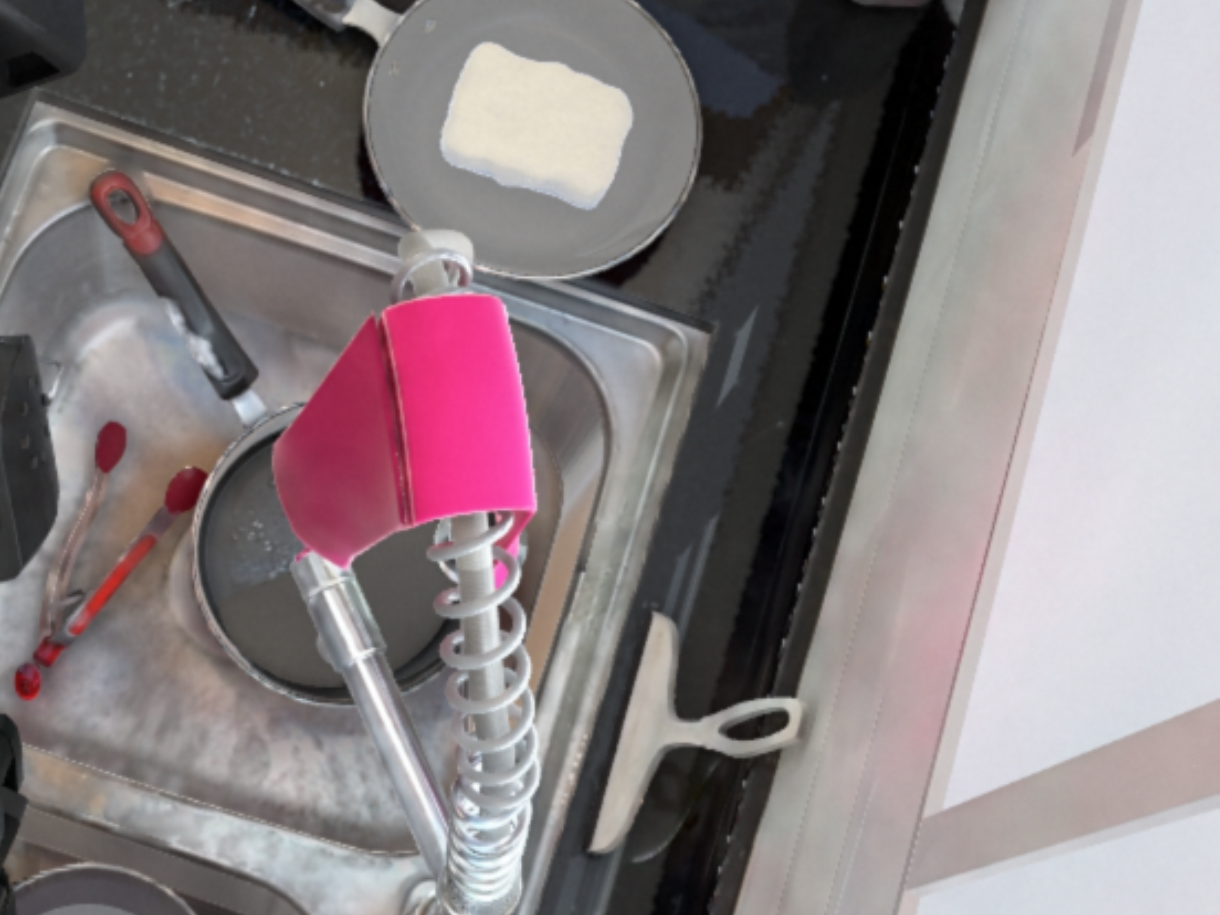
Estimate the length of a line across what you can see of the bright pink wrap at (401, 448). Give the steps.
Physical size ≈ 7.7 cm
Endpoints: (389, 307), (408, 528)
Apparent size = √((408 - 389)² + (528 - 307)²) = 222 px
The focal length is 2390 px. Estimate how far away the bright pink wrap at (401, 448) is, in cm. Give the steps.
Distance from the camera = focal length · physical size / apparent size = 2390 · 7.7 / 222 = 82.9 cm
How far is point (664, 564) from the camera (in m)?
1.390
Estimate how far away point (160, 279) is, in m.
1.436
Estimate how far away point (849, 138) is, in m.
1.480
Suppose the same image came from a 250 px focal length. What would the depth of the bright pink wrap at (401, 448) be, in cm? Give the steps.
Distance from the camera = focal length · physical size / apparent size = 250 · 7.7 / 222 = 8.7 cm
